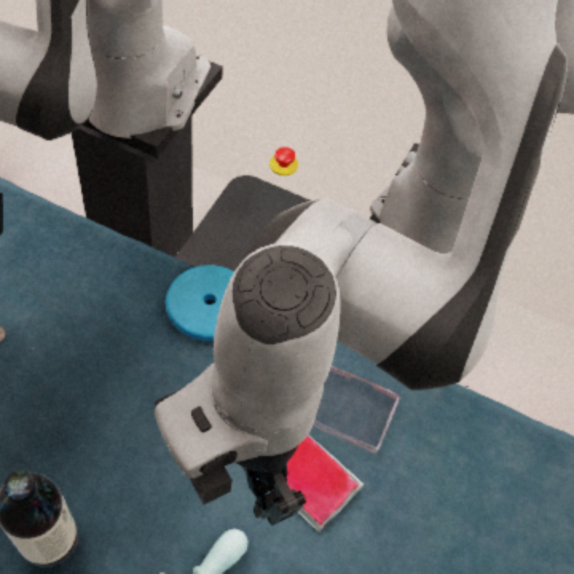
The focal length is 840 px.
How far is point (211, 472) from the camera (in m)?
0.665
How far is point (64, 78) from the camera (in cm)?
79.1
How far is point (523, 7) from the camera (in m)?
0.528
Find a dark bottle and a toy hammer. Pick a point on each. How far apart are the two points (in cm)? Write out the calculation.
Dark bottle: pixel (53, 542), depth ≈ 86.0 cm
Toy hammer: pixel (231, 550), depth ≈ 91.3 cm
Gap across the image ≈ 18.7 cm
Depth gap = 91.3 − 86.0 = 5.3 cm
Straight-line distance = √(gap across the image² + depth gap²) = √(18.7² + 5.3²) = 19.4 cm
